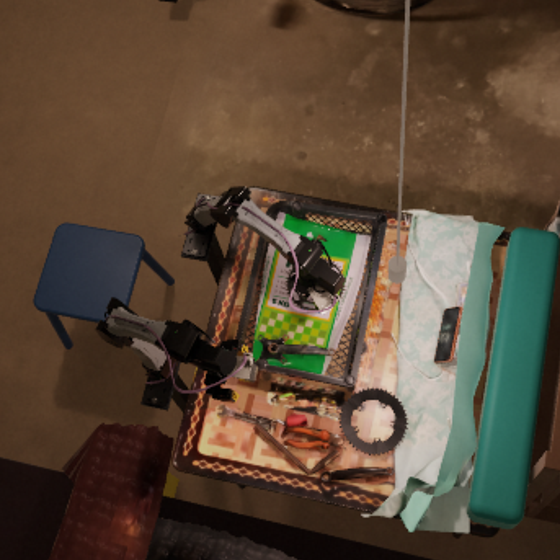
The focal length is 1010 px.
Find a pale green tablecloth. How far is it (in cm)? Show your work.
Pixel: (431, 387)
Edge pixels: (414, 530), (451, 213)
Size in pixels = sqrt((451 - 414)^2 + (530 - 213)^2) = 319 px
True size ≈ 91.1 cm
Distance from the camera = focal length * true size / size in pixels = 1010 * 91.1 / 319 = 288.4 cm
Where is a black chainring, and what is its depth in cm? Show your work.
Pixel: (389, 397)
Edge pixels: (351, 398), (396, 444)
Size in pixels = sqrt((396 - 351)^2 + (444 - 398)^2) = 64 px
True size ≈ 17.1 cm
Distance from the camera = focal length * true size / size in pixels = 1010 * 17.1 / 64 = 269.9 cm
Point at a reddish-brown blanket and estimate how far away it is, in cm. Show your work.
Pixel: (115, 549)
Edge pixels: (60, 524), (148, 545)
Size in pixels = sqrt((148 - 60)^2 + (545 - 524)^2) = 90 px
True size ≈ 26.9 cm
Distance from the camera = focal length * true size / size in pixels = 1010 * 26.9 / 90 = 301.9 cm
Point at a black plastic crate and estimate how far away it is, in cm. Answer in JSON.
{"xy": [376, 242], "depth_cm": 282.3}
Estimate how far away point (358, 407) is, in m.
2.75
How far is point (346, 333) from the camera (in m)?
2.83
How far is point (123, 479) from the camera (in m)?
2.93
